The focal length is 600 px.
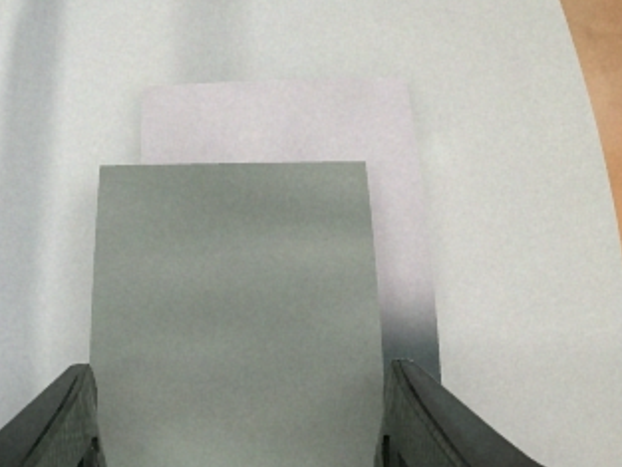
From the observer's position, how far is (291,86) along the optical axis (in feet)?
0.384

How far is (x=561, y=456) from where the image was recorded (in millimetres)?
106

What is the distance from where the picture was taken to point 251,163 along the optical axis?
0.359 ft

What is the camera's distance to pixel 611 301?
11.5 centimetres

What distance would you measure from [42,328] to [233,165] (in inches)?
1.86

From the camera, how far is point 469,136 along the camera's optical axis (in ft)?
0.394

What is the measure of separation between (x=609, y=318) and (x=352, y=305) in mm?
56

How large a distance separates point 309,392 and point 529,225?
5.5cm

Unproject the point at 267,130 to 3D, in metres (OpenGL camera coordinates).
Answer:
(-0.008, 0.020, -0.114)

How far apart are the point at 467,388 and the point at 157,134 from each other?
0.251ft

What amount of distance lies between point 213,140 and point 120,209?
0.023 meters

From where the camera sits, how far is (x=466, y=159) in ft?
0.389

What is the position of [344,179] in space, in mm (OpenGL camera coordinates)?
(6, 10, -111)

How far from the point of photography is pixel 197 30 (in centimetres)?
12.0

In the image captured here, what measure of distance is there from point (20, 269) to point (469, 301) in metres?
0.086

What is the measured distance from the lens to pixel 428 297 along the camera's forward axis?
0.359 feet

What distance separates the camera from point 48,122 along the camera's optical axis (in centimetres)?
11.2

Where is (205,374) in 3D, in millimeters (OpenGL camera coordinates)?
(-17, -24, -97)
